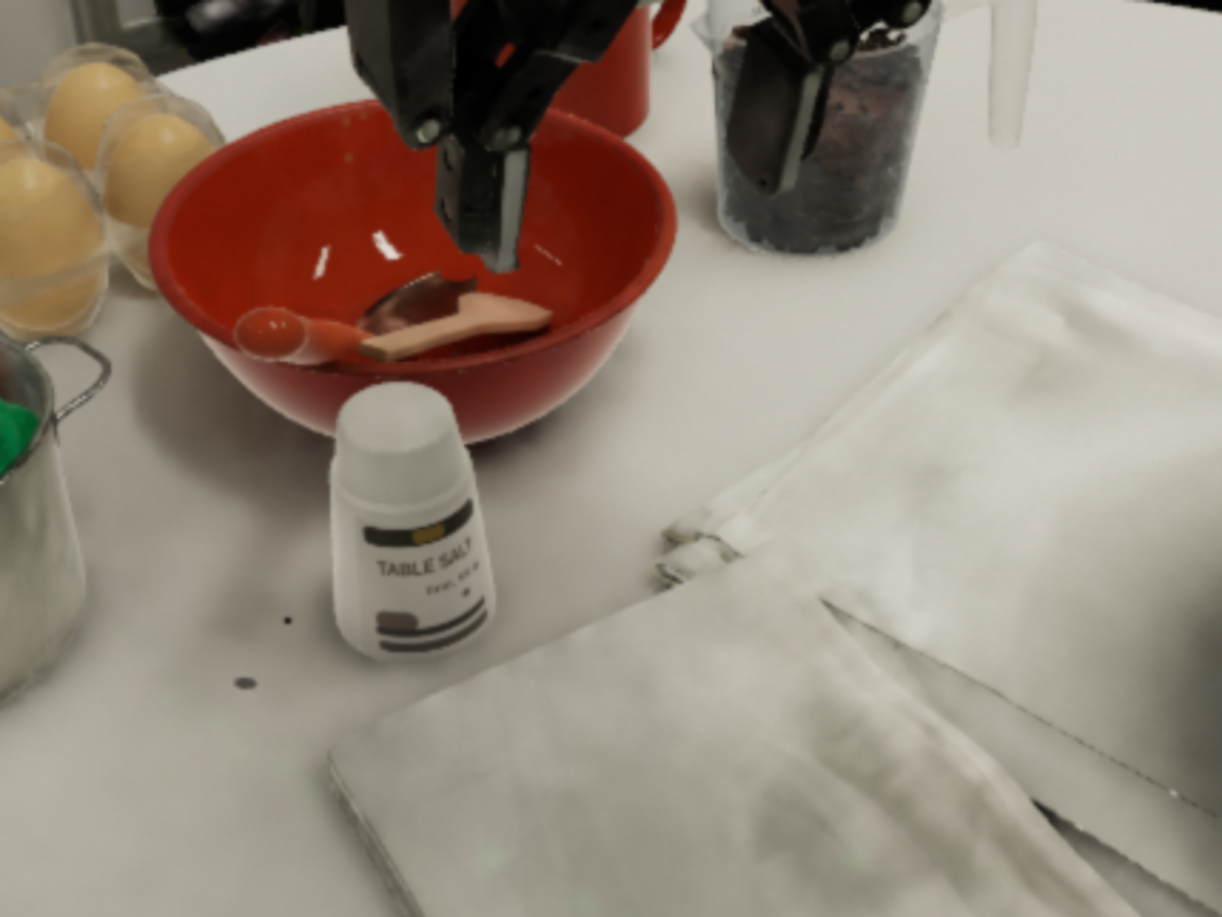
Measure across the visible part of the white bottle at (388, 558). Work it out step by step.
Physical size ~ 4.0 cm
Endpoints: (333, 562), (486, 552)
Apparent size = sqrt((486 - 333)**2 + (562 - 552)**2) = 153 px
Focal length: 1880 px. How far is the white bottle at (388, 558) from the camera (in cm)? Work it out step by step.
Depth = focal length * physical size / apparent size = 1880 * 4.0 / 153 = 49.2 cm
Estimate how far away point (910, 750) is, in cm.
45.5
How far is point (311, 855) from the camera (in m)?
0.449
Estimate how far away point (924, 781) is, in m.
0.448
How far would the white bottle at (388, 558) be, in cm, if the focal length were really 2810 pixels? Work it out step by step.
Depth = focal length * physical size / apparent size = 2810 * 4.0 / 153 = 73.5 cm
